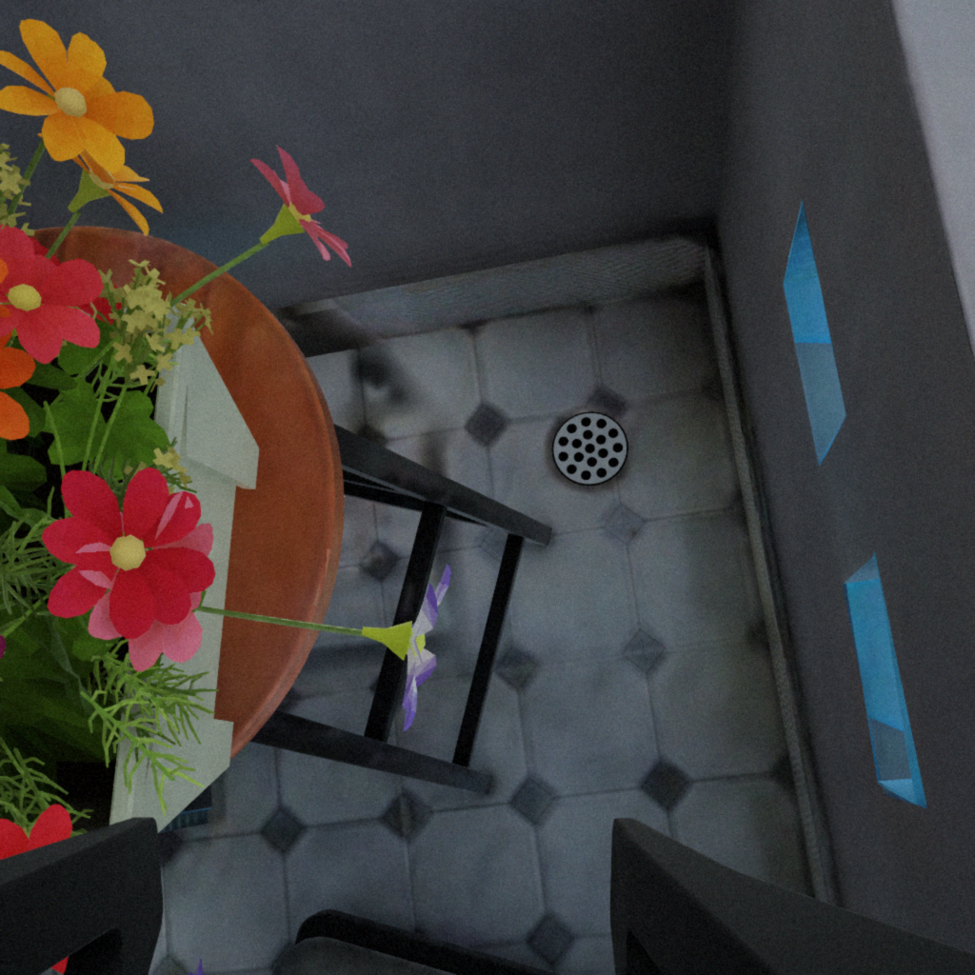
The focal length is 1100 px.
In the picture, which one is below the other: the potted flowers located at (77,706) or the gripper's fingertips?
the gripper's fingertips
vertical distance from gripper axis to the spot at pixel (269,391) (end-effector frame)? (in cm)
up: 0.4
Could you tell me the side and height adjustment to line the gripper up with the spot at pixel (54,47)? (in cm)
left: 7.9 and up: 11.4
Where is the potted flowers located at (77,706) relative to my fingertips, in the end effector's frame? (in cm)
left: 10.1, down: 5.2 and forward: 16.2
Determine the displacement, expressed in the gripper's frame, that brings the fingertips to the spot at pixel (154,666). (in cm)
left: 7.7, down: 3.8 and forward: 15.6
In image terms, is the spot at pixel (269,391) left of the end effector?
yes
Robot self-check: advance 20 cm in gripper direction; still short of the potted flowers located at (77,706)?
no
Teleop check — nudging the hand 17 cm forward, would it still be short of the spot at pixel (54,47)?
no
